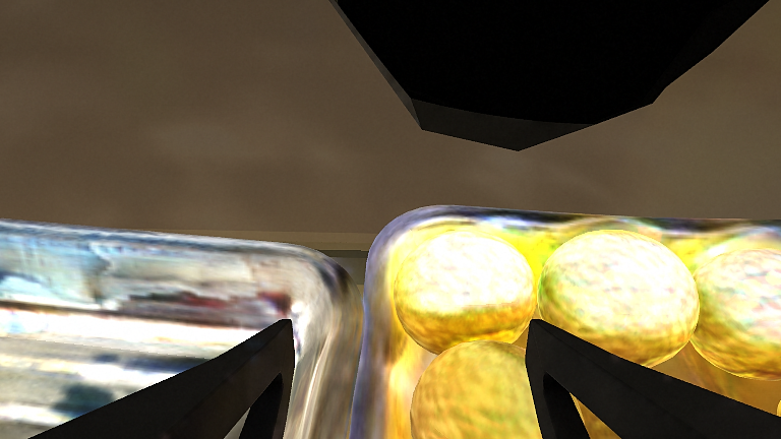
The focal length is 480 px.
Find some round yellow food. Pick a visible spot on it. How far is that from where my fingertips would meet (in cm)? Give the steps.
Where the fingertips would meet: pixel (410, 339), depth: about 12.8 cm
Round yellow food: pixel (496, 281), depth: about 17.5 cm
Ahead = object depth - fingertip depth = 17.5 - 12.8 = 4.7 cm
Right of the fingertips: about 3.3 cm
Down from the fingertips: about -0.9 cm
Distance = sqrt(ahead^2 + right^2 + down^2) = sqrt(4.7^2 + 3.3^2 + (-0.9)^2) = 5.8 cm
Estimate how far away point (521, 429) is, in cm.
13.6
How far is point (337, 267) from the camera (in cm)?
19.5
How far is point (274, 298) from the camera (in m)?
0.20
